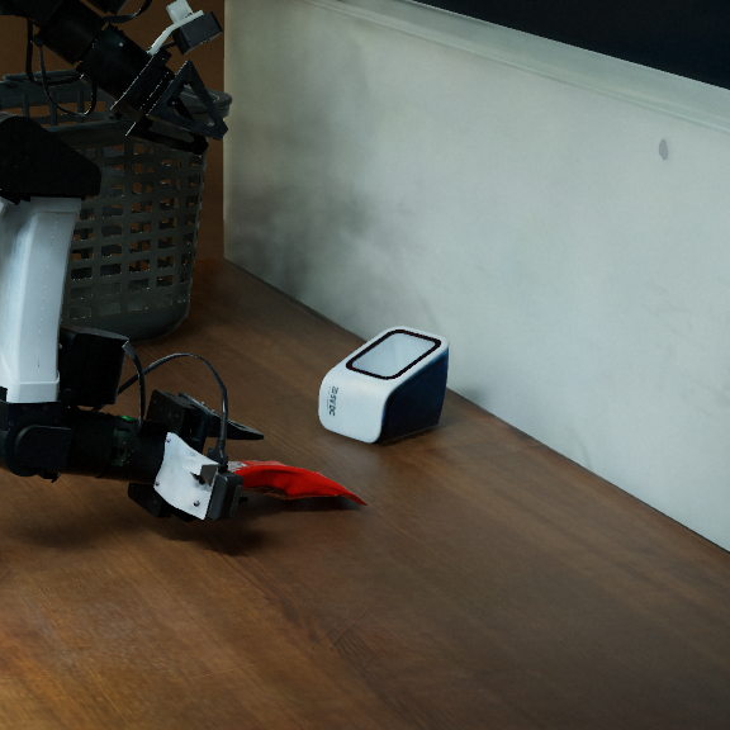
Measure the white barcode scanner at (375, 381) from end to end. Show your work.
Physical size ≈ 11.8 cm
Endpoints: (329, 370), (444, 399)
Size in the image = √((444 - 329)² + (399 - 370)²) = 119 px
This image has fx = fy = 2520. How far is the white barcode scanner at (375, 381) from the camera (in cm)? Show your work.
Distance = focal length × physical size / size in the image = 2520 × 11.8 / 119 = 249.9 cm
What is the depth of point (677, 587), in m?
2.111
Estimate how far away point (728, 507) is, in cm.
218.8
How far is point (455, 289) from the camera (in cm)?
264.3
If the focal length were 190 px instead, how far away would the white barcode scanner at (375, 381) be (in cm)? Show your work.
Distance = focal length × physical size / size in the image = 190 × 11.8 / 119 = 18.8 cm
